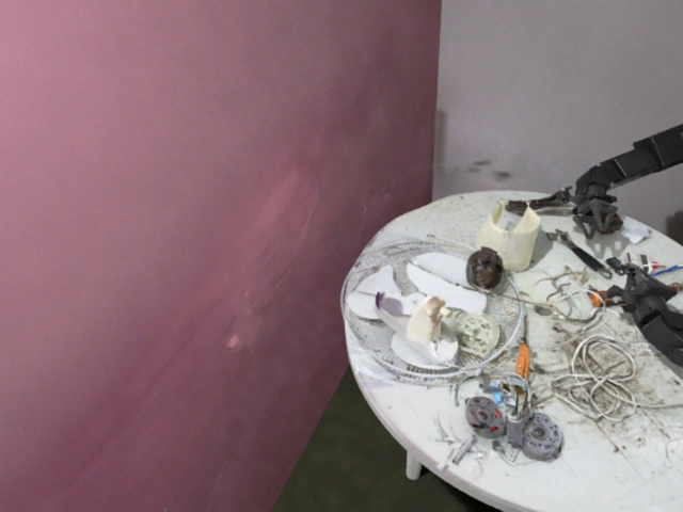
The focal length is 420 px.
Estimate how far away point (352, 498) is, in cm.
159.8
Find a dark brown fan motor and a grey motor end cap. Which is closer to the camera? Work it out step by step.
Dark brown fan motor: at (483, 273), depth ≈ 115.9 cm
Grey motor end cap: at (476, 413), depth ≈ 95.6 cm
Depths: 95.6 < 115.9
Answer: grey motor end cap
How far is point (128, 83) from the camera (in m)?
0.665
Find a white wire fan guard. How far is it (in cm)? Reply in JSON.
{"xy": [457, 372], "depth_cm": 100.2}
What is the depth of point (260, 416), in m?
1.339
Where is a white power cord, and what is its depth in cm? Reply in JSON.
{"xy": [634, 402], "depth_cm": 95.5}
